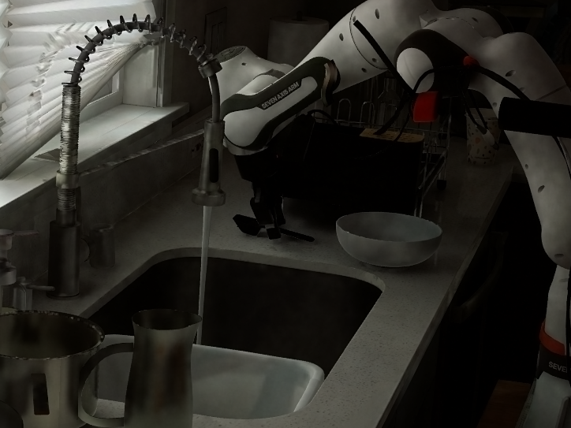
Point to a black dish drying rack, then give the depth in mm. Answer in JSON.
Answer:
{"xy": [364, 202], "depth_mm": 2786}

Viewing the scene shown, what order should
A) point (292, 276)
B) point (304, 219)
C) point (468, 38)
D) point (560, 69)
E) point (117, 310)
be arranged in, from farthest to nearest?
point (560, 69) → point (304, 219) → point (292, 276) → point (117, 310) → point (468, 38)

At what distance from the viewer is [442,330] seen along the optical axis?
270.0 centimetres

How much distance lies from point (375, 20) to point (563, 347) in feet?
1.843

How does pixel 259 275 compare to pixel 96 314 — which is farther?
pixel 259 275

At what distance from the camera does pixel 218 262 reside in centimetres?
269.4

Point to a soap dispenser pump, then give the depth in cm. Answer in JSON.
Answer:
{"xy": [1, 271], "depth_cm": 202.0}

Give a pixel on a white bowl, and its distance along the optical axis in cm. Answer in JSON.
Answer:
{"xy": [414, 232], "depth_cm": 273.0}

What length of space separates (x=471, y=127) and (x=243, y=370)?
50.28 inches

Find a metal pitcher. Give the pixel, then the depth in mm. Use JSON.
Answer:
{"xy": [147, 403], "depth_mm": 1822}

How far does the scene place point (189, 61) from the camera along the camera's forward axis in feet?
10.387

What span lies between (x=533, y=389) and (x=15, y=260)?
2.818 ft

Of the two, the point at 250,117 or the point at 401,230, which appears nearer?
the point at 250,117

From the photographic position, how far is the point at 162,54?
2947 millimetres

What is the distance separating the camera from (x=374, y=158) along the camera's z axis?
276.0 cm

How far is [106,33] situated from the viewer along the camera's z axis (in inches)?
89.66

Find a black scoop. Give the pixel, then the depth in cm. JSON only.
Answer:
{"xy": [244, 223], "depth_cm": 276.0}

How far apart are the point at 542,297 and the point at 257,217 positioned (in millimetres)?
1084

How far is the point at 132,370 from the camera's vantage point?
6.016 feet

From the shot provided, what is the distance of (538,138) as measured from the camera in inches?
86.23

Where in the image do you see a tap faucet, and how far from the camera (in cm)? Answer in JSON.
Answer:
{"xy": [61, 233], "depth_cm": 234.0}

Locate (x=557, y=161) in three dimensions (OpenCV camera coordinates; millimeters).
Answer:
(386, -75, 2181)

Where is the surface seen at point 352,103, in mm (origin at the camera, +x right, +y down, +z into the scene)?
(155, -254, 3541)
